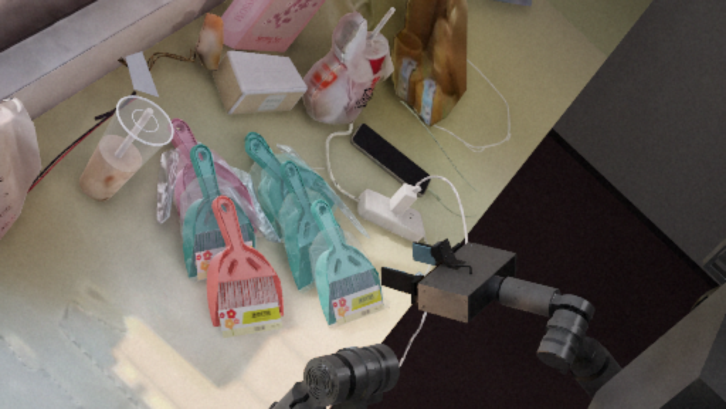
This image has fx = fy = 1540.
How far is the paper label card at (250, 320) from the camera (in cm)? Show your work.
Actual span ≈ 3.9 cm
Opposite edges: (248, 306), (252, 333)
Span in the image = √((252 - 248)² + (333 - 306)²) = 27 px
Distance = focal length · actual span / span in the image = 1540 · 3.9 / 27 = 222.4 cm
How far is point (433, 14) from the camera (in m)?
3.088
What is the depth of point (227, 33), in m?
2.660
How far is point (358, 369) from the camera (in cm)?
157.1
